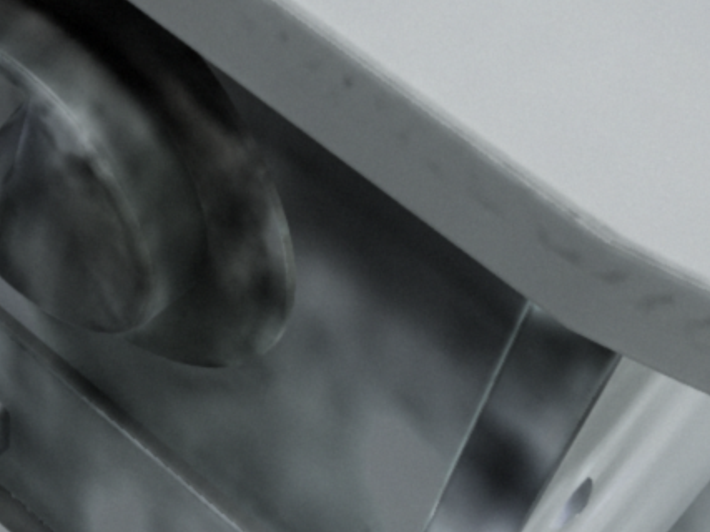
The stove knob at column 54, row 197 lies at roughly 17.9cm from the camera.
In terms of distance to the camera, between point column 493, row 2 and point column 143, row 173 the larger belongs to point column 143, row 173.
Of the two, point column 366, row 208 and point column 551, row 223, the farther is point column 366, row 208.
